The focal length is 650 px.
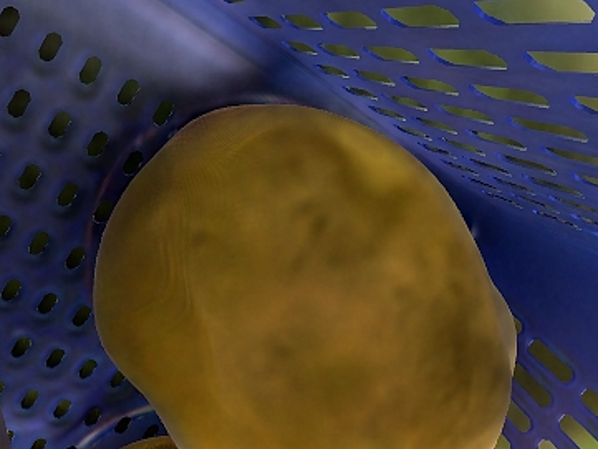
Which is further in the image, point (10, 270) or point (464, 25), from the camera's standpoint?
point (10, 270)

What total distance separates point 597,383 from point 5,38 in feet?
0.422

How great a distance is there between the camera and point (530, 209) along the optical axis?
0.126 meters

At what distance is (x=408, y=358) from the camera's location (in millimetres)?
91

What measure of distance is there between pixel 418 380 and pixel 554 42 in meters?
0.055

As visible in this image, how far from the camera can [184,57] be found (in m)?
0.129

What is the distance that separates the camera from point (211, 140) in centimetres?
10.5

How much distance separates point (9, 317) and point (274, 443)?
0.074m

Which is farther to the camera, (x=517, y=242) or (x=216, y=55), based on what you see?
(x=517, y=242)

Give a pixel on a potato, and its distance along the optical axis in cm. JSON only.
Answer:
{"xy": [277, 370], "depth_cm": 8.8}

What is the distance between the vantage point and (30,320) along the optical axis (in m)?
0.143

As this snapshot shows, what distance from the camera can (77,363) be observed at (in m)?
0.149

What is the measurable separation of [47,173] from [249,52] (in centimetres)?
4.5

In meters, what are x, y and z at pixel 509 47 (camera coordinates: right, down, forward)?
(0.019, -0.016, 0.058)

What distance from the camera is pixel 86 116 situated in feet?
0.423

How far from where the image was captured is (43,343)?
145mm

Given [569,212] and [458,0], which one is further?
[569,212]

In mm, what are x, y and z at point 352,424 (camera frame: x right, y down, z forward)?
(8, 29, 91)
